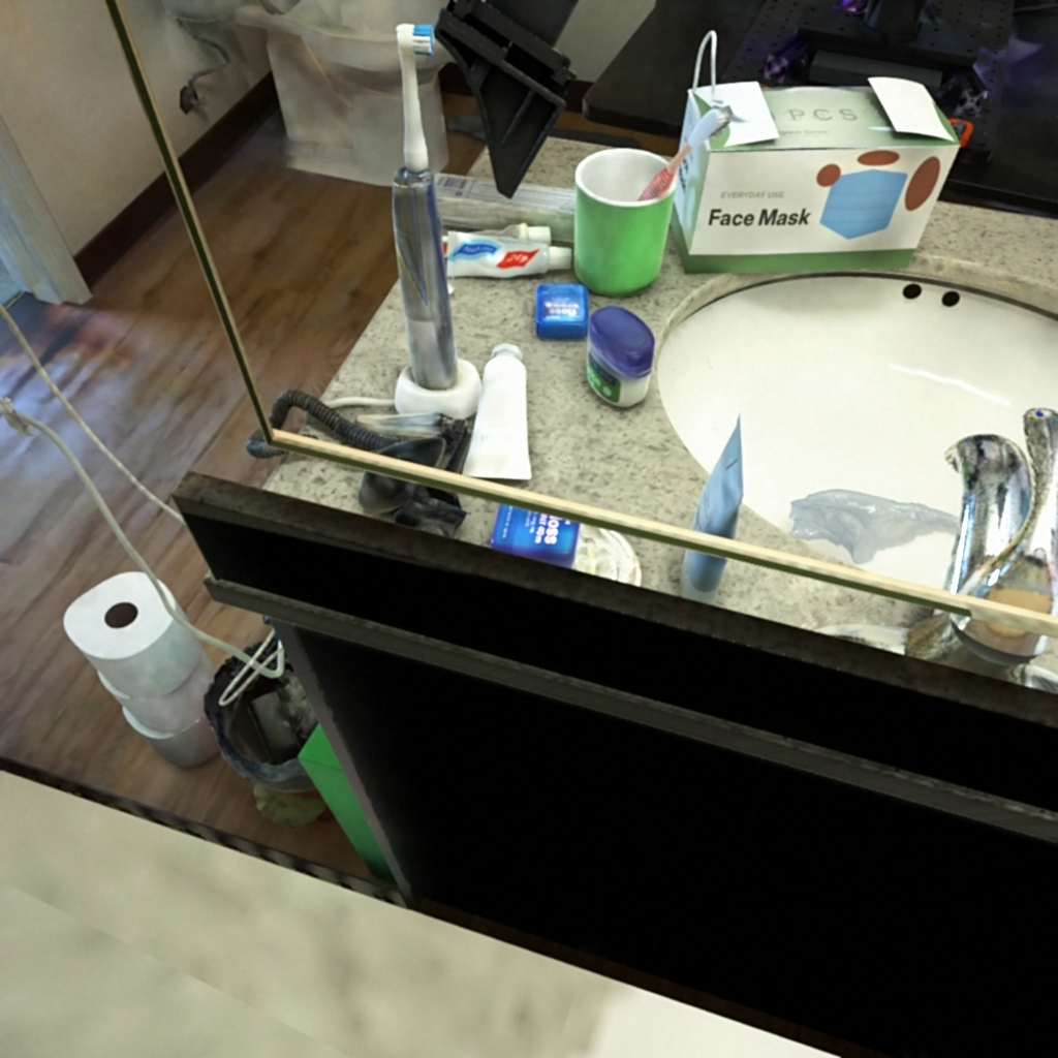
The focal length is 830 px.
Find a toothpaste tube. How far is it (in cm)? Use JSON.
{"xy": [502, 262], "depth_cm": 67.5}
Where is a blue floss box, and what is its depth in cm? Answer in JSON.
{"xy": [566, 310], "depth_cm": 63.4}
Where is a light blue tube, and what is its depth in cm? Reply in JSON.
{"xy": [708, 518], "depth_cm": 43.3}
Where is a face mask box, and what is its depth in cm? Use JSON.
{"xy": [887, 182], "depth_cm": 62.7}
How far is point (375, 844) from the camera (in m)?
1.068
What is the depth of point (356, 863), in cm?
122.4
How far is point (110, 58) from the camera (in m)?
1.903
